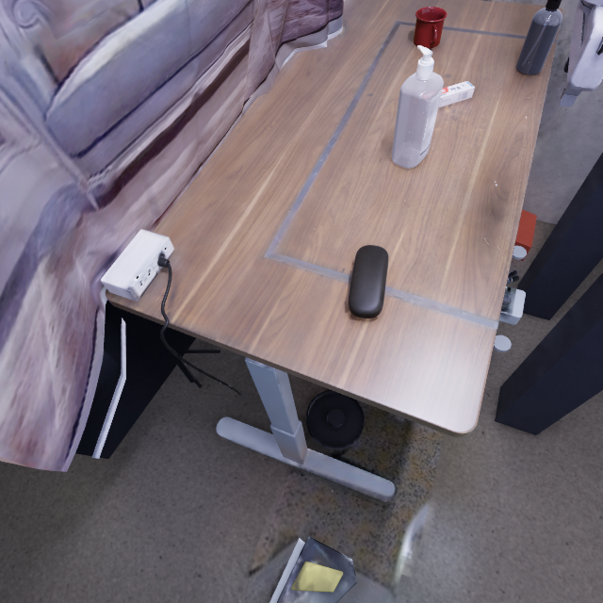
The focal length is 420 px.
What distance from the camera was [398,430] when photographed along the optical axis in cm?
152.1

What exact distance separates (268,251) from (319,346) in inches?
9.81

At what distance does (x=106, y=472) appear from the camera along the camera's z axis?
4.945 ft

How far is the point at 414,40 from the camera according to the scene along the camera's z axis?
128.5cm

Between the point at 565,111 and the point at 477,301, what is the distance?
128.7 cm

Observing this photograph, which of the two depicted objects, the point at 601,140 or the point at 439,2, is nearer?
the point at 439,2

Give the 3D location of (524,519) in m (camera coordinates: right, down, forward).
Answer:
(0.714, 0.699, 1.342)

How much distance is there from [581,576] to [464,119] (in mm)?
1368

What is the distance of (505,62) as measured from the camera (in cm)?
120.8

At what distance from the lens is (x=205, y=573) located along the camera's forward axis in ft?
4.330

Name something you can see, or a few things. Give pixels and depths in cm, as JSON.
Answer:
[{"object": "red cup", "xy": [429, 25], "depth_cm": 122.1}, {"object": "black case", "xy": [367, 285], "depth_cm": 77.2}, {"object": "dispenser bottle", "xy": [419, 105], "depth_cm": 84.9}, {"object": "white power socket box", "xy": [126, 285], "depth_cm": 80.2}, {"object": "toothpaste box", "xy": [457, 91], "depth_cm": 109.5}, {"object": "black disc", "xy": [340, 431], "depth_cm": 147.7}]

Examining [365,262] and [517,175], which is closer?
[365,262]

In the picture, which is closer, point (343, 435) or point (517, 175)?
point (517, 175)

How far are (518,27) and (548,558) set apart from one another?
64.69 inches

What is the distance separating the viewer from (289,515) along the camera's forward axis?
139.3 centimetres

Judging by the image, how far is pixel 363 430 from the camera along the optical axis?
152.9cm

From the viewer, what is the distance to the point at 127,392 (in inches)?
43.73

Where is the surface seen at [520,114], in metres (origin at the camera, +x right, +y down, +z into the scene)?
(0.562, -0.480, 1.075)
